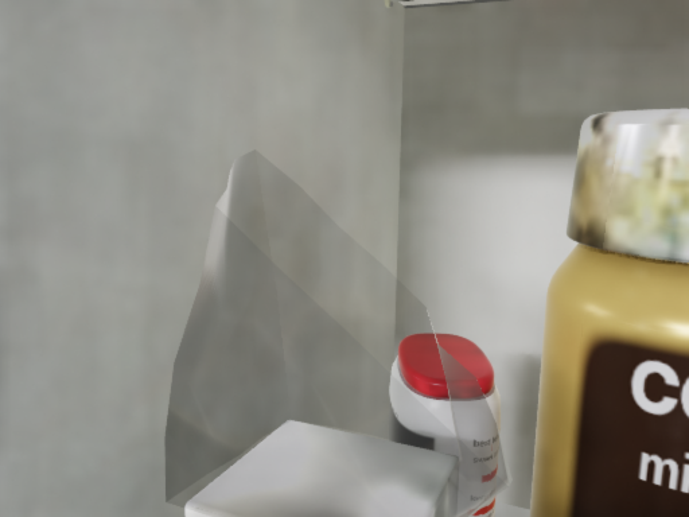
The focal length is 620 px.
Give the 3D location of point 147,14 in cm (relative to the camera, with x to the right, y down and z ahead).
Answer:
(-4.5, -5.6, 14.2)

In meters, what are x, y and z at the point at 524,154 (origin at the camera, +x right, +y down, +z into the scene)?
(0.082, -0.048, 0.285)

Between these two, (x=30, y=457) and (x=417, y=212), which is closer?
(x=30, y=457)

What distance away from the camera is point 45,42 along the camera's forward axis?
0.12 metres

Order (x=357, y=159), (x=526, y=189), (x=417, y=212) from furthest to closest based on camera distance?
(x=417, y=212), (x=526, y=189), (x=357, y=159)

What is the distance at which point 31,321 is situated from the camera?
121mm

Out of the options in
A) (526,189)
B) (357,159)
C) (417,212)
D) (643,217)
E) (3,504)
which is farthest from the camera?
(417,212)

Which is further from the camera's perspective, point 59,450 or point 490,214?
point 490,214

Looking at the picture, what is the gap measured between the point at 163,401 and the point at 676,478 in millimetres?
124

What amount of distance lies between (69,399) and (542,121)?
227 millimetres

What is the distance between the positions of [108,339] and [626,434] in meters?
0.12

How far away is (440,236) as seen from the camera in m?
0.31

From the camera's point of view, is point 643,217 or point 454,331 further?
point 454,331

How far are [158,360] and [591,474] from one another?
0.369ft

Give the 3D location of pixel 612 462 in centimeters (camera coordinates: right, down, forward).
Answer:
(6.5, 5.0, 15.2)

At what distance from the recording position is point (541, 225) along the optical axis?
0.941 ft

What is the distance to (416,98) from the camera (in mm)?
301

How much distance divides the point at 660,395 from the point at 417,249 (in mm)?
178

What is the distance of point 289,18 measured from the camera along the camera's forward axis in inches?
7.88

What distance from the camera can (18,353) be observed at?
0.12 meters

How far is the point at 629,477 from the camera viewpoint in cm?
14.9

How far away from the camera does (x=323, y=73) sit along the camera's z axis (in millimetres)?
225

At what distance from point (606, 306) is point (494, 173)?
0.15 meters
